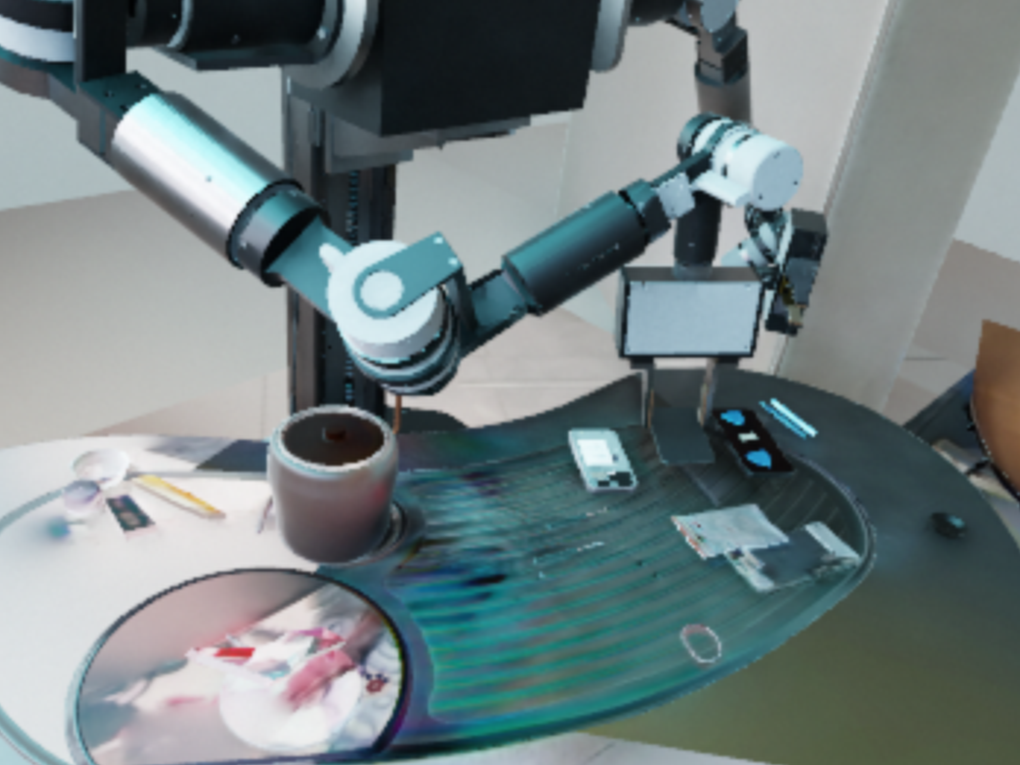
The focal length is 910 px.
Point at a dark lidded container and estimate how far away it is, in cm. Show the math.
Location: (315, 508)
Edge pixels: (269, 486), (395, 486)
Size in pixels = 395 - 269 = 126 px
Real size ~ 11.0 cm
Depth = focal length * real size / size in pixels = 910 * 11.0 / 126 = 79.4 cm
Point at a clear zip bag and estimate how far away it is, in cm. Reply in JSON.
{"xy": [716, 531], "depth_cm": 97.6}
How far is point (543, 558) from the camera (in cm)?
90.5
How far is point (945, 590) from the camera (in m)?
0.962
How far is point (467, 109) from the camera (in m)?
1.017
